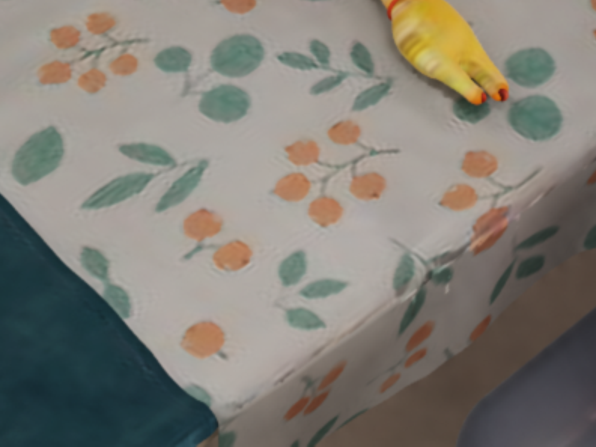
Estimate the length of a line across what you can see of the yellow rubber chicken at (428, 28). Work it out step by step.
True size ≈ 4.3 cm
Endpoints: (402, 55), (451, 6)
Size in the image = √((451 − 402)² + (55 − 6)²) = 69 px
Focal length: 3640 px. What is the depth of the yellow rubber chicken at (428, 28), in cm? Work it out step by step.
Depth = focal length × true size ÷ size in the image = 3640 × 4.3 ÷ 69 = 226.8 cm
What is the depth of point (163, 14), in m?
2.28
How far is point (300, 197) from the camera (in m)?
2.19
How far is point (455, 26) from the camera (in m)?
2.23
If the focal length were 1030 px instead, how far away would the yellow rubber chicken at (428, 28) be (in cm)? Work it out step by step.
Depth = focal length × true size ÷ size in the image = 1030 × 4.3 ÷ 69 = 64.2 cm
